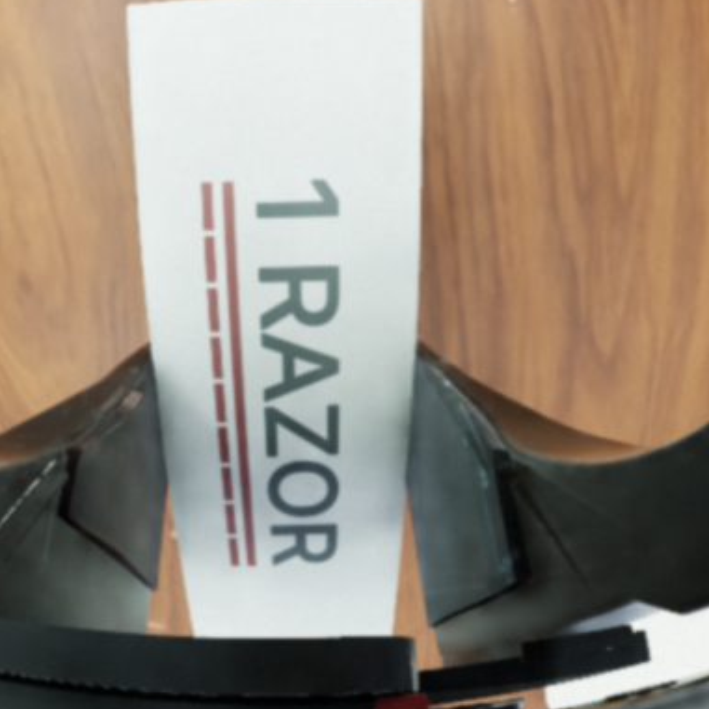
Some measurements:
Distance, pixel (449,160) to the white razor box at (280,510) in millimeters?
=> about 113 millimetres
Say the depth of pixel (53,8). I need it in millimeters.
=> about 149 millimetres
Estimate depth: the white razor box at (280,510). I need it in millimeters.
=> about 142 millimetres
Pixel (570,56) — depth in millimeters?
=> about 169 millimetres
